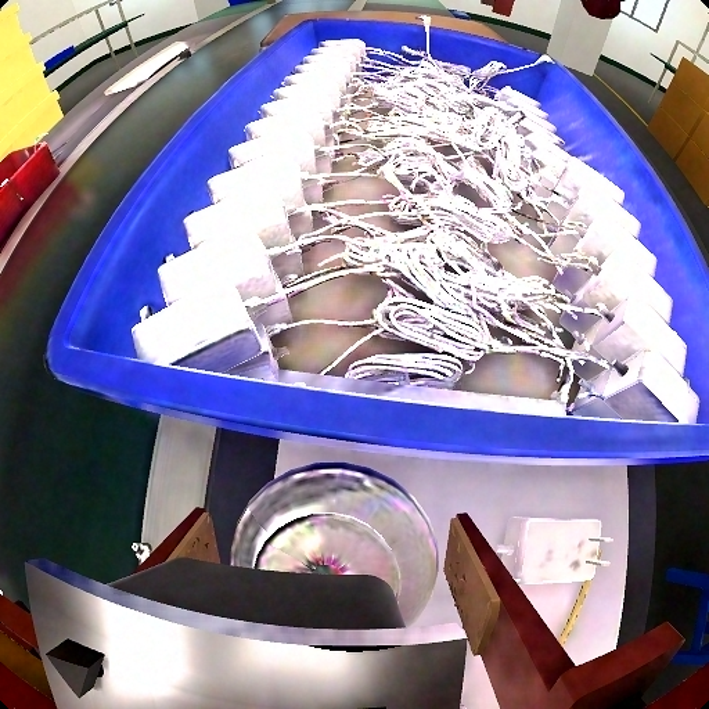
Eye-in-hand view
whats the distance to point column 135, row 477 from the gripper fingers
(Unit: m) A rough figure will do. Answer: 0.15
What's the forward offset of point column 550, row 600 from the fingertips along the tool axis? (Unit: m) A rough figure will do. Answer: 0.04
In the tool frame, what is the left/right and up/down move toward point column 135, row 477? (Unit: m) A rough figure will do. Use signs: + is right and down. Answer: -0.13, 0.02
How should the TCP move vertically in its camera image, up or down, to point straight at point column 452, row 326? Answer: up
